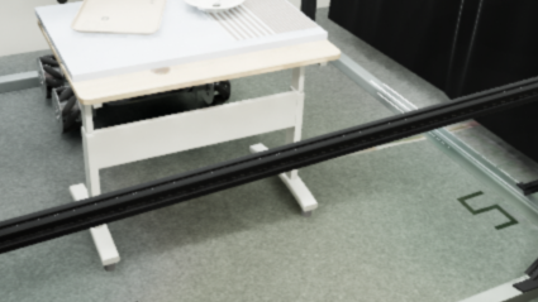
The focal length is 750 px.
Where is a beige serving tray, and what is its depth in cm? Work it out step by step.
Pixel: (142, 6)
Opposite edges: (80, 7), (164, 11)
Size in pixels = sqrt((164 - 80)**2 + (11 - 7)**2) = 84 px
Real size ~ 26.9 cm
Depth = focal length * real size / size in pixels = 750 * 26.9 / 84 = 240.2 cm
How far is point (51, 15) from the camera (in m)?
2.35
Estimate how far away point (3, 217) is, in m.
2.53
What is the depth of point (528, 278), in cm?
228.9
